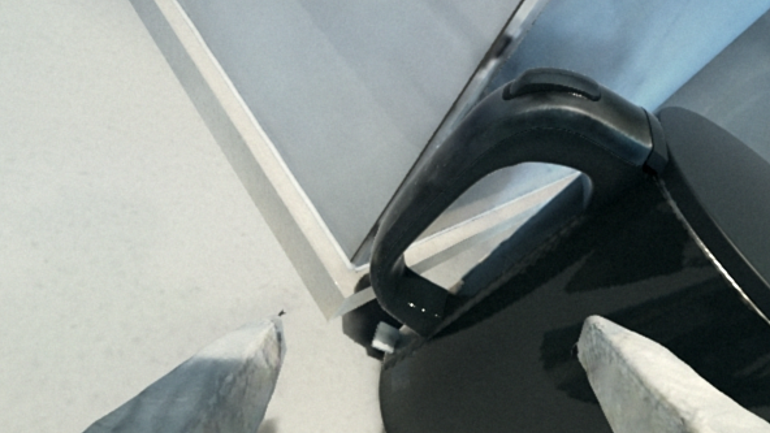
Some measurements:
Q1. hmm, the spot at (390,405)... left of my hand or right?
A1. Left.

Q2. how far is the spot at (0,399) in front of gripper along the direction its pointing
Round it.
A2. 8 centimetres.

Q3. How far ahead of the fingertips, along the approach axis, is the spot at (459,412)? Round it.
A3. 8 centimetres.

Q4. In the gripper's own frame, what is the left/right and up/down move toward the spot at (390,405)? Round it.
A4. Left by 2 centimetres; down by 14 centimetres.

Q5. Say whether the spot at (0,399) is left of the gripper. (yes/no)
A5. Yes.

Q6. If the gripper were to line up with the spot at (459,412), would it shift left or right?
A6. Right.

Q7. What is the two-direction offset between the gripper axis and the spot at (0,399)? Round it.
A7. Left by 20 centimetres; down by 9 centimetres.

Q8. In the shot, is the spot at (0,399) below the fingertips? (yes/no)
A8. Yes.

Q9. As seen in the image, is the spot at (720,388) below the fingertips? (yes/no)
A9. Yes.

